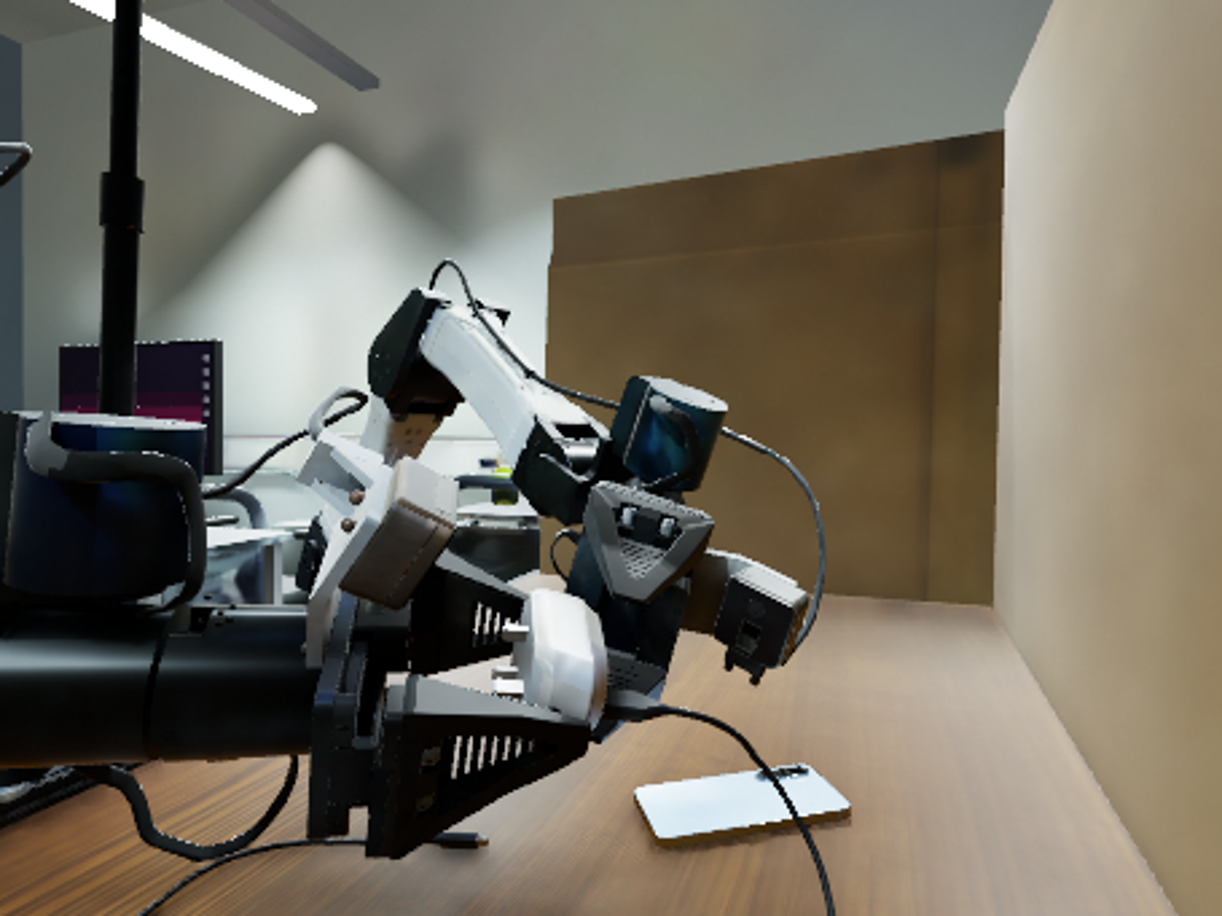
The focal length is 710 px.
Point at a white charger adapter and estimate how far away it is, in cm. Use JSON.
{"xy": [549, 656], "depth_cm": 28.8}
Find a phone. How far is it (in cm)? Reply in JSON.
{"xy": [694, 801], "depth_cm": 51.4}
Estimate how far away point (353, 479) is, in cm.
27.2
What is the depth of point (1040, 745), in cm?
62.6
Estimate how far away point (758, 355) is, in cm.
124.5
